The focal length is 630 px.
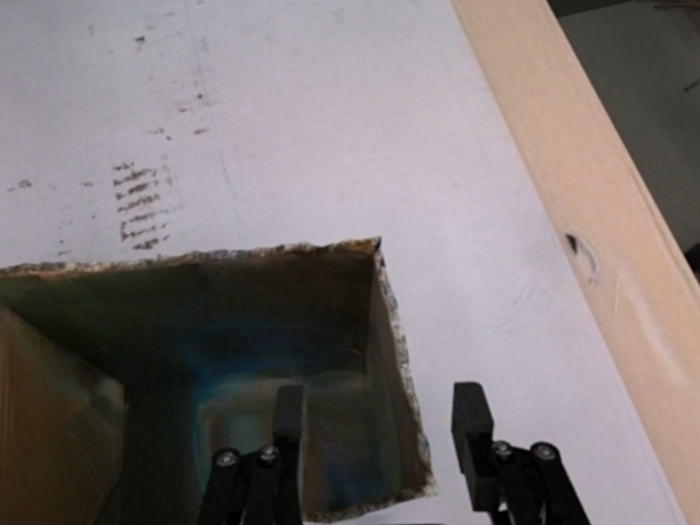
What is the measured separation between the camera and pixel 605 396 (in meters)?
0.378

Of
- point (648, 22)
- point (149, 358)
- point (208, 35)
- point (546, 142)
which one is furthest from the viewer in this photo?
point (648, 22)

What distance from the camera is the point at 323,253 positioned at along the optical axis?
23.6 centimetres

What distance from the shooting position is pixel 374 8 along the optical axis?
50.2 cm

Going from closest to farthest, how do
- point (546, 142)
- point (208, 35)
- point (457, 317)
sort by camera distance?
1. point (457, 317)
2. point (546, 142)
3. point (208, 35)

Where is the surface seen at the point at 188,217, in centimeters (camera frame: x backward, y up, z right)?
(-42.9, 3.1, -11.0)

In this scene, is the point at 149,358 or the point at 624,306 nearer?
the point at 149,358

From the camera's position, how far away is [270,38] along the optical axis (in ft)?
1.610

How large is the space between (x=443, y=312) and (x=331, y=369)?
8.1 centimetres

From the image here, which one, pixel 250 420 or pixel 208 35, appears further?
pixel 208 35

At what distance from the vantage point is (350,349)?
0.362 metres

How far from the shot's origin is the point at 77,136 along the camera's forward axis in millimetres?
456

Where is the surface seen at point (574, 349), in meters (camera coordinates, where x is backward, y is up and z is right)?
(-0.390, -0.054, 0.139)

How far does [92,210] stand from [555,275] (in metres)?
0.315

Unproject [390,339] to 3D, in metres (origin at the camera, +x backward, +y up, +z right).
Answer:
(-0.237, -0.029, 0.015)

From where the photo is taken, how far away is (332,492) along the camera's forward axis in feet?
1.158

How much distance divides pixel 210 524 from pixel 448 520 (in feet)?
0.812

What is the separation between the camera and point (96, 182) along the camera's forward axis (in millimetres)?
440

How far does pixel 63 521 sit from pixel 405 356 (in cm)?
17.2

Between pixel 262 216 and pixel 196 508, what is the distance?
18.8cm

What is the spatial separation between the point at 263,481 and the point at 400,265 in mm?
276

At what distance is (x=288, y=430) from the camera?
165 mm

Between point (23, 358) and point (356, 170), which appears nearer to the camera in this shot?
point (23, 358)
